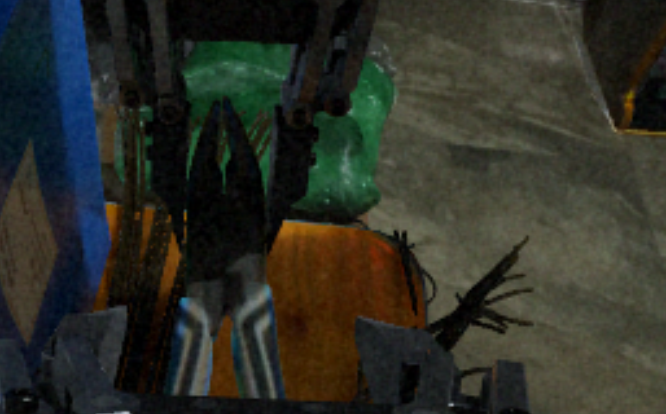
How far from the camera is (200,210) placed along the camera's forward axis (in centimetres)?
29.5

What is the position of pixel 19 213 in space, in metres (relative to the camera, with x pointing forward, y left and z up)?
(0.328, 0.141, -0.003)

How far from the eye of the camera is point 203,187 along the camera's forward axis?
0.302m

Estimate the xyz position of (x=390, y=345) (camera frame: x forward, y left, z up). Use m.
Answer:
(0.189, -0.013, -0.034)

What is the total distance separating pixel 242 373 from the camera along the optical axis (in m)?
0.263

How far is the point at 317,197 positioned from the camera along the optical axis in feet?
3.148

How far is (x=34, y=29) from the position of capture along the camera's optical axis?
11.98 inches

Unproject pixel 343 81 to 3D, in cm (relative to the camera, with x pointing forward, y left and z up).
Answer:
(24.6, -0.2, 3.9)

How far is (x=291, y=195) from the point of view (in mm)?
277

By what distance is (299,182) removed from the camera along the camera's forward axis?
274mm

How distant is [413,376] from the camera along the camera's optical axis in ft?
0.582

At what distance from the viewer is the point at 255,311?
0.273 m
